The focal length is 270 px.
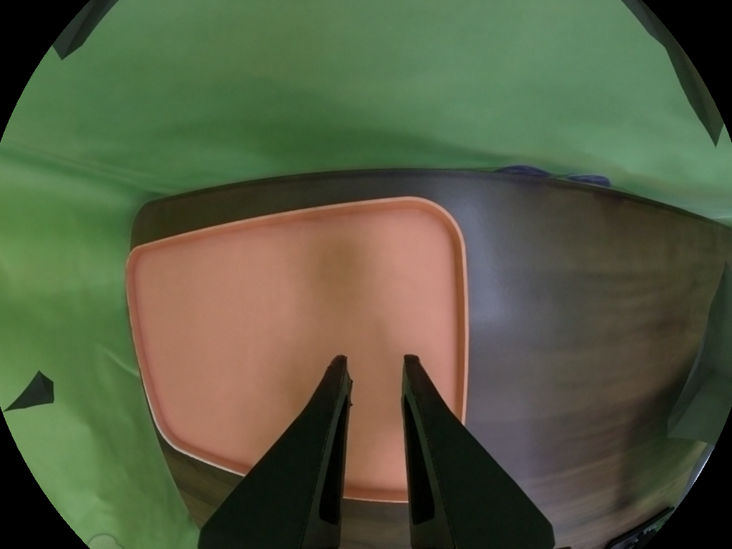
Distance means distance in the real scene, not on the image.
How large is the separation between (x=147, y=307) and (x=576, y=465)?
47.7cm

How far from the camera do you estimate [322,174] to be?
0.674 feet

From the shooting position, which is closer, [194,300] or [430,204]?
[430,204]

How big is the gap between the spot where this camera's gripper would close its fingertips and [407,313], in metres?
0.065

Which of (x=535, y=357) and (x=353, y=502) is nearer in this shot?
(x=535, y=357)

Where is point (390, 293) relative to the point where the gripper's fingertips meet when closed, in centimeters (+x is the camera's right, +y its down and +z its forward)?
(1.1, -2.3, 6.2)

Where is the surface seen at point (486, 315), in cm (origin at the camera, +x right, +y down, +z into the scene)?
(9.1, 3.1, 18.7)

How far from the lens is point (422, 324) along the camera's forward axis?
15.7cm

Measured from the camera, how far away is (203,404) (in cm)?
19.7

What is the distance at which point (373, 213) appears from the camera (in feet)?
0.518

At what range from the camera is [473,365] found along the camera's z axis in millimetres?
189

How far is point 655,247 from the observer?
0.507ft

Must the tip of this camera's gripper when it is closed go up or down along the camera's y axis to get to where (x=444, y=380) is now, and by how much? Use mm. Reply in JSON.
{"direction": "down", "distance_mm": 33}

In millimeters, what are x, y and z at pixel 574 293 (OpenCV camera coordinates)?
(172, 16, 174)

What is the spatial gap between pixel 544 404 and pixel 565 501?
0.172m

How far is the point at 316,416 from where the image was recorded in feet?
0.202

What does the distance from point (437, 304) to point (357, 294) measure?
49 mm

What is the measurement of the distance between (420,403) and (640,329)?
27.1 cm

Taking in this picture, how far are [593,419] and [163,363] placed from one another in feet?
1.424

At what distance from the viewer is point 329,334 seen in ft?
0.553

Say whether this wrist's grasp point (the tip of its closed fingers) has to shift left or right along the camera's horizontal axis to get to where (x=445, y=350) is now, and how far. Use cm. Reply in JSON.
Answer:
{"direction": "right", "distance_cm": 4.5}

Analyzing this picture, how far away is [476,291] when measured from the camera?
188 millimetres

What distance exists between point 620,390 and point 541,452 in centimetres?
10.3

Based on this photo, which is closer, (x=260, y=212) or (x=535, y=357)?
(x=535, y=357)

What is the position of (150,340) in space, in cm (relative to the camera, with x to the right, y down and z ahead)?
(-22.3, 6.8, 20.9)
